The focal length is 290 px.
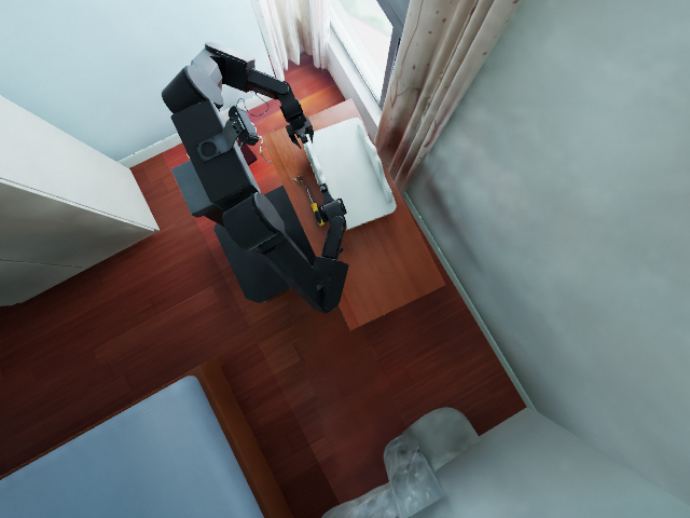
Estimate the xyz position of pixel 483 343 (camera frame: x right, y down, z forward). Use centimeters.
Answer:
(94.8, 57.9, 197.6)

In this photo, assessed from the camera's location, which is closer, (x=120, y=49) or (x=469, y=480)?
(x=120, y=49)

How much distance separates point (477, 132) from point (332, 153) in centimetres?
60.2

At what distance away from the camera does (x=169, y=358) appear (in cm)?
195.7

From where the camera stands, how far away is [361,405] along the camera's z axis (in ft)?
6.324

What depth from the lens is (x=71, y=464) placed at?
142.5cm

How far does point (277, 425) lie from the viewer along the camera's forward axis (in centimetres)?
191.1

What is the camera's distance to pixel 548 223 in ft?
3.180

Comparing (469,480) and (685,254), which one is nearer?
(685,254)

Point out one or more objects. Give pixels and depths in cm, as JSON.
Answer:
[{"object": "wavy panel", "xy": [384, 185], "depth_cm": 126.2}]

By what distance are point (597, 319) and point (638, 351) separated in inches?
5.04

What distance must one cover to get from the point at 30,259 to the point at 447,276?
8.192 feet

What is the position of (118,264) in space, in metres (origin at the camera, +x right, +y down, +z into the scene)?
(-1.594, 0.042, 2.028)

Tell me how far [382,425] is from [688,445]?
1.407 metres

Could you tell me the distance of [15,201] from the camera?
47.44 inches

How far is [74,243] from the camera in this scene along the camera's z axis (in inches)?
65.37

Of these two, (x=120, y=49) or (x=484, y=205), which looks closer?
(x=484, y=205)

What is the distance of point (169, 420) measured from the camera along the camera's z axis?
145.0 cm
